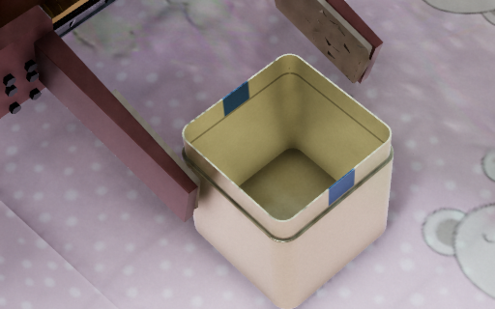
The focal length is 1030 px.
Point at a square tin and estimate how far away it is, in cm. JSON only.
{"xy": [295, 219], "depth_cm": 27.7}
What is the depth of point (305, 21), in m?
0.339
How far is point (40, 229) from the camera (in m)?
0.338
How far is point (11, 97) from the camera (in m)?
0.324
